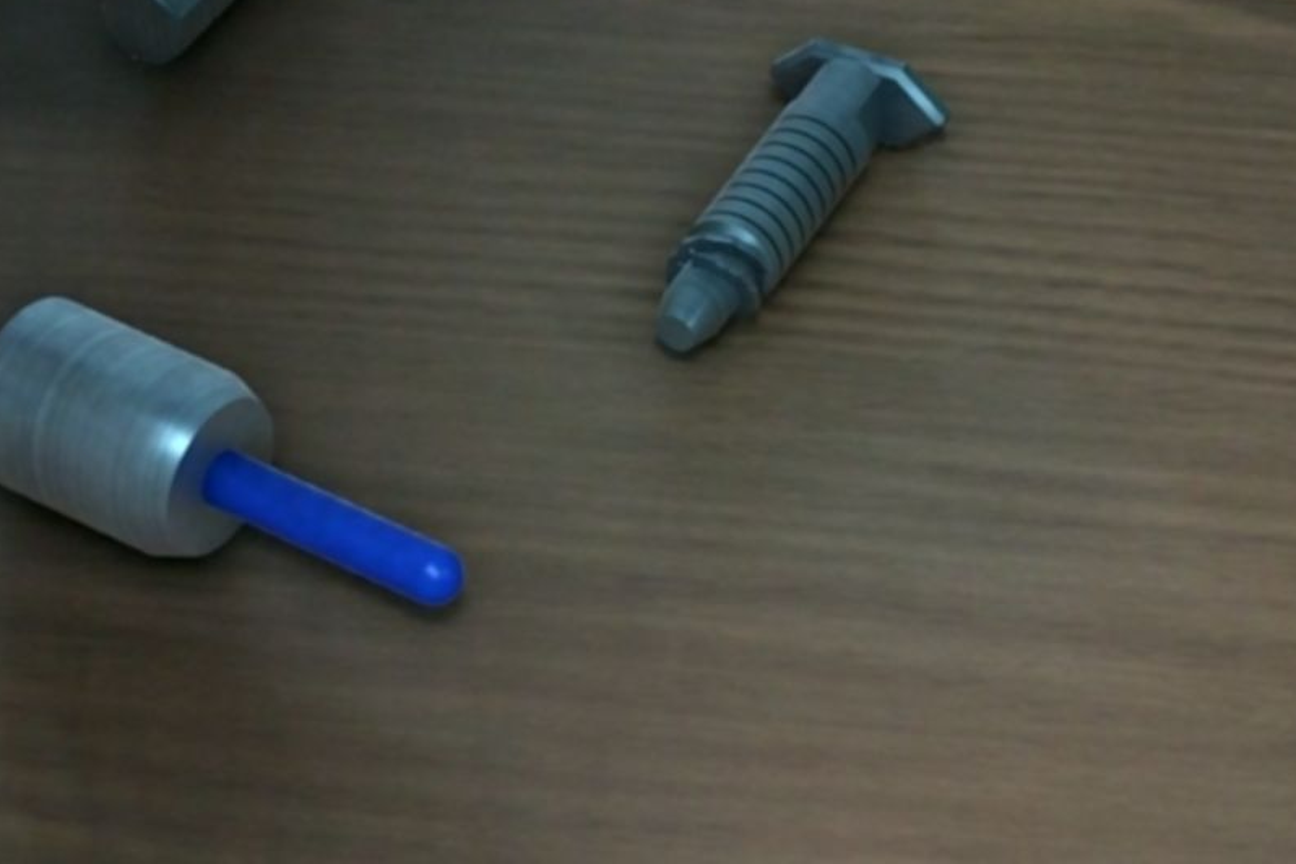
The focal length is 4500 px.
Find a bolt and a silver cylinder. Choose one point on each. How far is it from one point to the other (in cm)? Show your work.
Bolt: at (765, 228), depth ~ 47.7 cm
Silver cylinder: at (49, 421), depth ~ 44.7 cm
Difference in the image plane ~ 7.4 cm
Depth difference = 47.7 - 44.7 = 3.0 cm
Distance = sqrt(difference in the image plane**2 + depth difference**2) = sqrt(7.4**2 + 3.0**2) = 8.0 cm
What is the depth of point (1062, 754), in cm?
43.4
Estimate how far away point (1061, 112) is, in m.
0.507
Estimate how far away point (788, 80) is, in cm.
50.2
